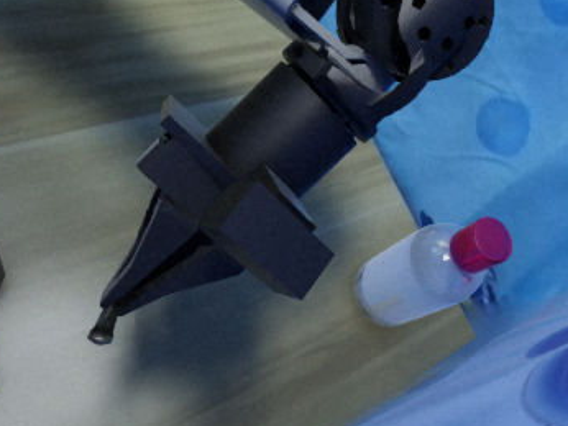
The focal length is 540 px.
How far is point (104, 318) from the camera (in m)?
0.272
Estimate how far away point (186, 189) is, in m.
0.247
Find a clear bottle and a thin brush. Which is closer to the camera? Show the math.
Clear bottle: pixel (388, 284), depth ~ 50.3 cm
Thin brush: pixel (102, 338), depth ~ 26.2 cm
Comparison: 26.2 < 50.3
Closer to the camera: thin brush
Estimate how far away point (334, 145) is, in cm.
26.4
